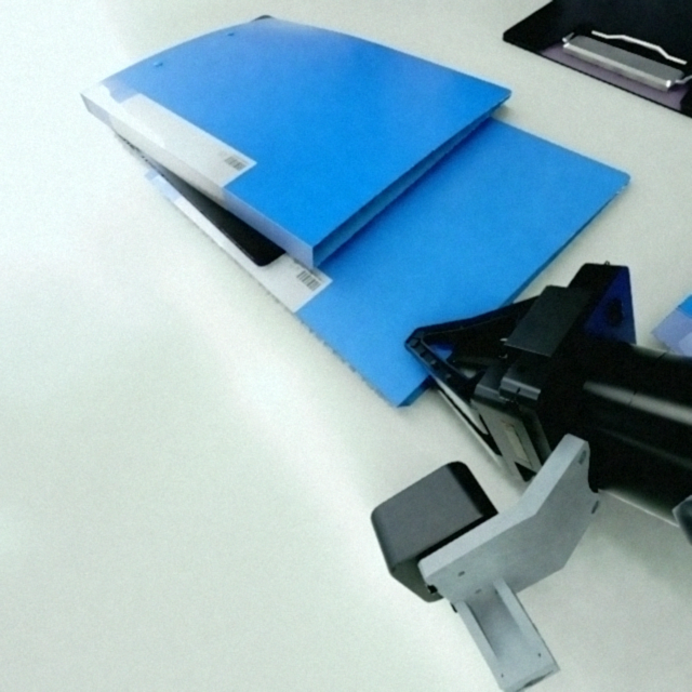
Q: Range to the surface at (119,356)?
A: The depth is 287 millimetres.
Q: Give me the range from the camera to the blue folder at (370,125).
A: 302 millimetres or so.
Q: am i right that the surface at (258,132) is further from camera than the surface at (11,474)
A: yes
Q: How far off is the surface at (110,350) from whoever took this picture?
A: About 291 millimetres.
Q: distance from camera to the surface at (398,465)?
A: Around 220 millimetres.
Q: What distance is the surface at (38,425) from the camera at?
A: 272 millimetres or so.
